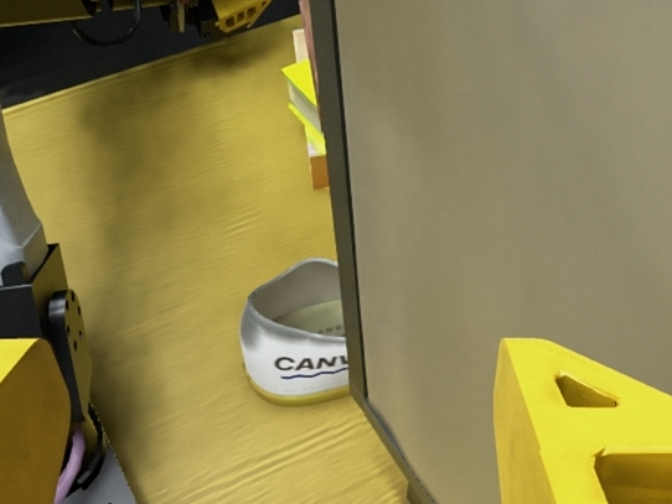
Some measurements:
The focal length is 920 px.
Query: Looking at this photo, what's the depth of the yellow book near <305, 108>?
Result: Maybe 736 millimeters.
Query: Say the depth of the point at <0, 343>.
Result: Roughly 99 millimeters.
Query: Which of the point at <637, 227> and the point at <15, 227> is at the front, depth-wise?
Result: The point at <637, 227> sits closer.
Query: How far is the point at <10, 360> from me, looking through this camera?
Result: Estimated at 96 millimeters.
